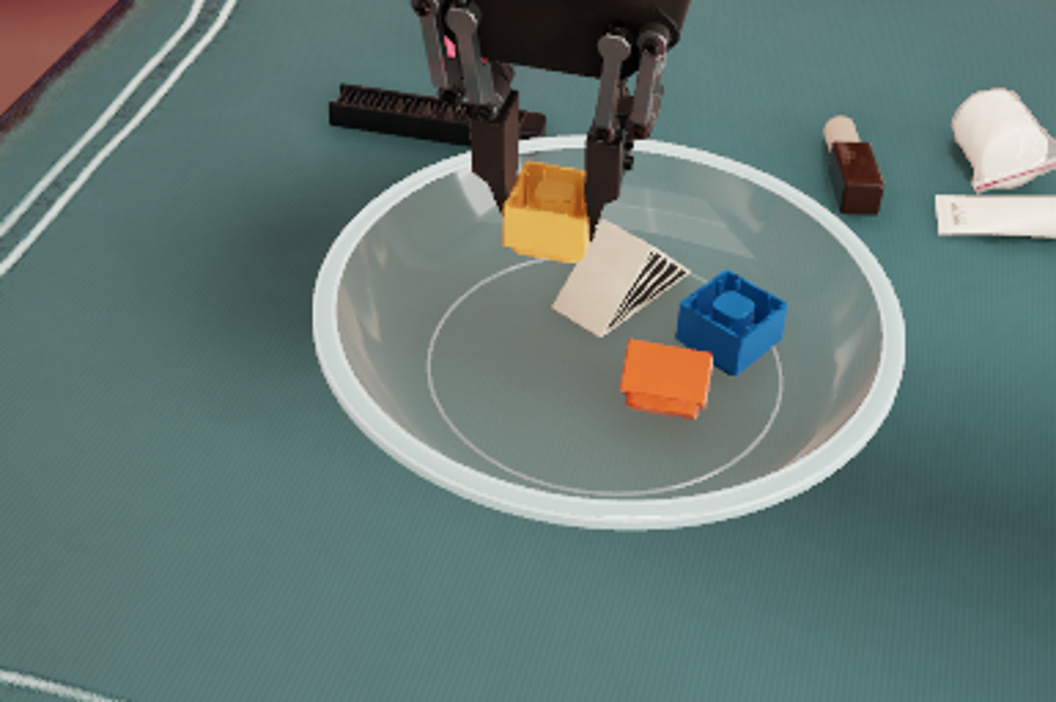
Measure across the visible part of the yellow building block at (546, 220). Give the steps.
Real size ~ 3.7 cm
Edge pixels: (540, 257), (557, 167)
Size in the image = sqrt((557 - 540)**2 + (257 - 167)**2) = 92 px
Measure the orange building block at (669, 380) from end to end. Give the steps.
Real size ~ 3.2 cm
Edge pixels: (622, 373), (707, 387)
Size in the image = sqrt((707 - 622)**2 + (387 - 373)**2) = 86 px
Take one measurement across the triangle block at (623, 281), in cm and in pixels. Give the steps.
Real size ~ 4.4 cm
Edge pixels: (593, 334), (647, 242)
Size in the image = sqrt((647 - 593)**2 + (334 - 242)**2) = 107 px
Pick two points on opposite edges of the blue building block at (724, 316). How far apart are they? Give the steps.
Real size ~ 3.9 cm
Edge pixels: (691, 293), (770, 348)
Size in the image = sqrt((770 - 691)**2 + (348 - 293)**2) = 96 px
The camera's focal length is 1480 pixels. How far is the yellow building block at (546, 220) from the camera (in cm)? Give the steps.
Distance = focal length * real size / size in the image = 1480 * 3.7 / 92 = 59.5 cm
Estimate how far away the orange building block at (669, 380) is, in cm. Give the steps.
Distance = focal length * real size / size in the image = 1480 * 3.2 / 86 = 55.1 cm
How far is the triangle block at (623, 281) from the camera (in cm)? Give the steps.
Distance = focal length * real size / size in the image = 1480 * 4.4 / 107 = 60.9 cm
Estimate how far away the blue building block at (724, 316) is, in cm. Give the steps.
Distance = focal length * real size / size in the image = 1480 * 3.9 / 96 = 60.1 cm
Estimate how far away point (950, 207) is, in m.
0.705
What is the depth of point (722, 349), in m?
0.591
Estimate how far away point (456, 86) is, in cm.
52.3
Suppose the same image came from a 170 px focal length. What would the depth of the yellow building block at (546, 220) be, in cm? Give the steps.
Distance = focal length * real size / size in the image = 170 * 3.7 / 92 = 6.8 cm
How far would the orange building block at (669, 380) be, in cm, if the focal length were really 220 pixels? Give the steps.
Distance = focal length * real size / size in the image = 220 * 3.2 / 86 = 8.2 cm
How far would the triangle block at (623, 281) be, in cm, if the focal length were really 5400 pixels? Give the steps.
Distance = focal length * real size / size in the image = 5400 * 4.4 / 107 = 222.1 cm
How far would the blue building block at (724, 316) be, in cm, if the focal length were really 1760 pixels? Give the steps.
Distance = focal length * real size / size in the image = 1760 * 3.9 / 96 = 71.5 cm
